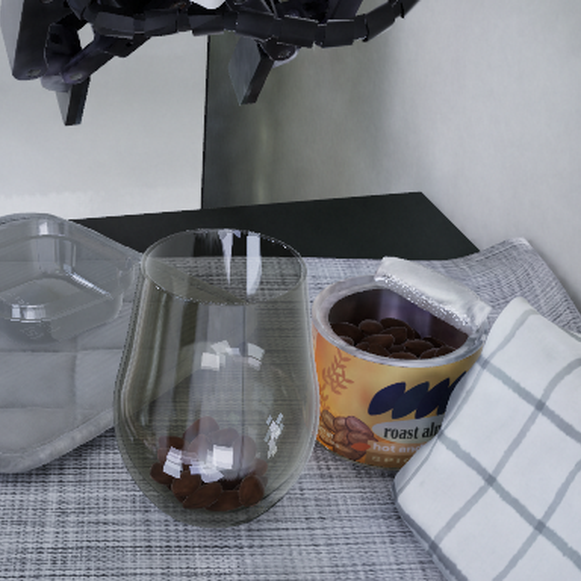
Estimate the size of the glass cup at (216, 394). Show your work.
Physical size ~ 13.0 cm
Edges: (216, 228), (216, 528)
Size in pixels = 528 - 228 = 300 px
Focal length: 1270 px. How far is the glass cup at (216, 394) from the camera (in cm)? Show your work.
Distance = focal length * physical size / size in pixels = 1270 * 13.0 / 300 = 55.0 cm
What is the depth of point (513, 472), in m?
0.546
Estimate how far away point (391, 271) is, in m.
0.648
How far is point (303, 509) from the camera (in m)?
0.585
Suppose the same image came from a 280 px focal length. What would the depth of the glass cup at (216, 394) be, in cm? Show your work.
Distance = focal length * physical size / size in pixels = 280 * 13.0 / 300 = 12.1 cm
